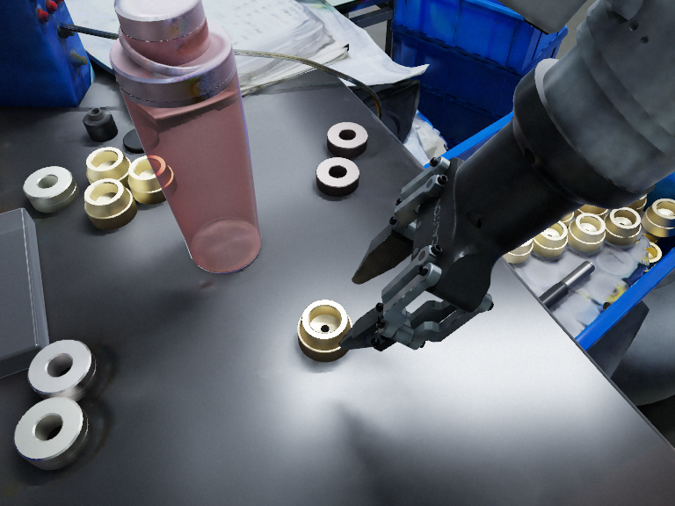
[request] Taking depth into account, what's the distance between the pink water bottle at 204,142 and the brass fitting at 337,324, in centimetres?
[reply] 15.7 cm
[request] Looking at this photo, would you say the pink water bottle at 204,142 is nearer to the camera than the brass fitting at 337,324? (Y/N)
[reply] Y
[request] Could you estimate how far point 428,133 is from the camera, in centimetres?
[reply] 86.7 cm
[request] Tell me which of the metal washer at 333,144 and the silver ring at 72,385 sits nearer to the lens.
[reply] The silver ring
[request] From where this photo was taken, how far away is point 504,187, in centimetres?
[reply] 22.7 cm
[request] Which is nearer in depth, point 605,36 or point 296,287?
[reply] Point 605,36
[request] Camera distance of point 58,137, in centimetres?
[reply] 53.6 cm
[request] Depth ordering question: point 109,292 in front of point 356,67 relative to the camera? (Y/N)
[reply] Y
